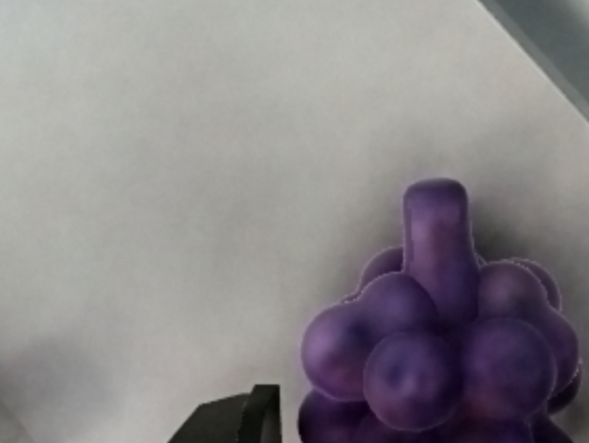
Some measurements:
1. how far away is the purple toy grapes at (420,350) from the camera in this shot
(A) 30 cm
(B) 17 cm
B
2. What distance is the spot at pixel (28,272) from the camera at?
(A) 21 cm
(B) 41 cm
A
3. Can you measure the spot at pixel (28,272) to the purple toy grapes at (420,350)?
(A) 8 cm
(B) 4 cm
A
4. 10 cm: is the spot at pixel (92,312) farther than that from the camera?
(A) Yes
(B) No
A
